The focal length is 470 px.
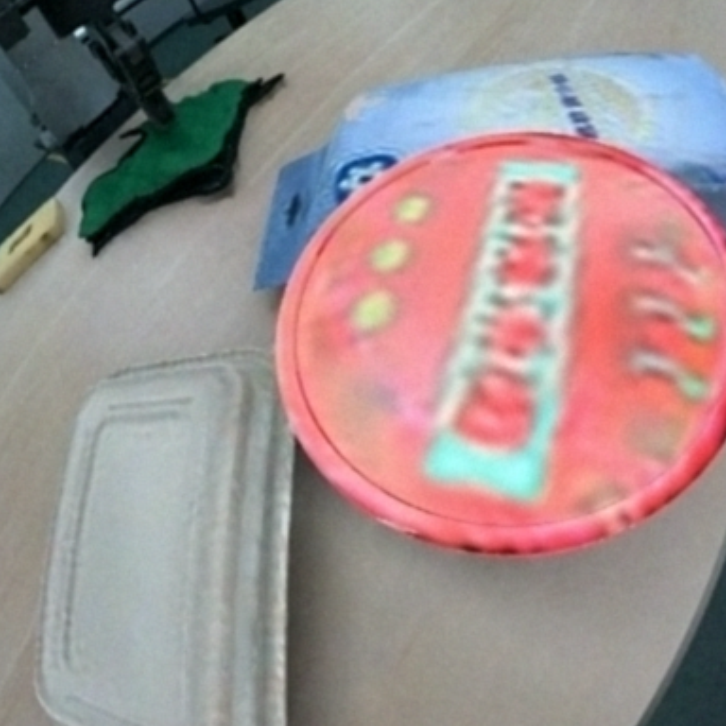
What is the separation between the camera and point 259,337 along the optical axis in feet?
0.82

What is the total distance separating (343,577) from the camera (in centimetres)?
17.7

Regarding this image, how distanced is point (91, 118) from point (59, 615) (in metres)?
0.69

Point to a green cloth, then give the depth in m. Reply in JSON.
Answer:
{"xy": [159, 180], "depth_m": 0.338}

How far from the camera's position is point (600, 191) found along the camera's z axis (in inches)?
3.83

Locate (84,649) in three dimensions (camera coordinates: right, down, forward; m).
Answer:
(-0.106, 0.114, 0.135)

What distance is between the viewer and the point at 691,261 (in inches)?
3.20

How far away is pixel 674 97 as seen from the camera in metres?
0.15

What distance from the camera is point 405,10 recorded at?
42.1 centimetres

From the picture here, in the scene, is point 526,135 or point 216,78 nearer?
point 526,135

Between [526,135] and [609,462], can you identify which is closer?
[609,462]

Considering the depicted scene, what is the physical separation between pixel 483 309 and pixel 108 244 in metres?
0.37

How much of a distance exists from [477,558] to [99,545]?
5.74 inches

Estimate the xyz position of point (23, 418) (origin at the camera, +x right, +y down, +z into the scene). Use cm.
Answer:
(-25.7, 5.1, 29.0)

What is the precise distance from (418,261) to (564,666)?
0.15 metres

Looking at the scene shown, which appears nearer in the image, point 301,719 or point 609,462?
point 609,462

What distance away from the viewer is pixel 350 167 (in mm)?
191

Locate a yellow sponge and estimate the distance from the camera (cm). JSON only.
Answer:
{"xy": [51, 229], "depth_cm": 39.3}

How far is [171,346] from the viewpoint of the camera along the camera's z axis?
0.27m
